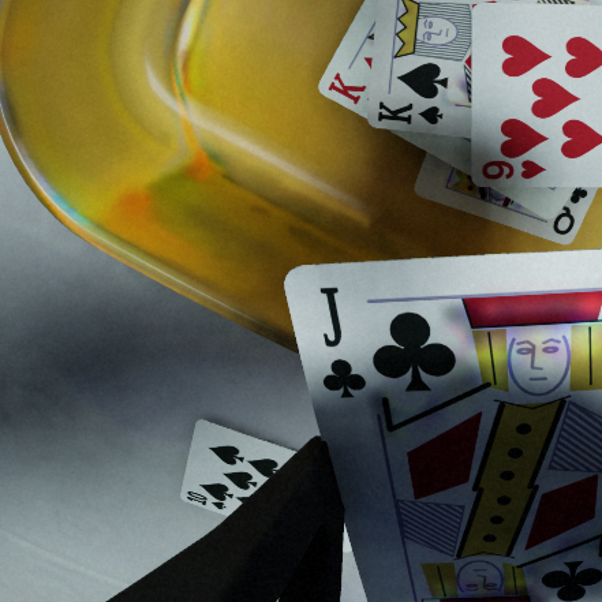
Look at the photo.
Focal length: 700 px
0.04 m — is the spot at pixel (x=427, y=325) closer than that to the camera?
no
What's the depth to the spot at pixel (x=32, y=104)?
0.182 m
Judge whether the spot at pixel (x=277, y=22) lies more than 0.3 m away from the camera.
no
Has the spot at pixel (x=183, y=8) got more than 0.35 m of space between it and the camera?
no
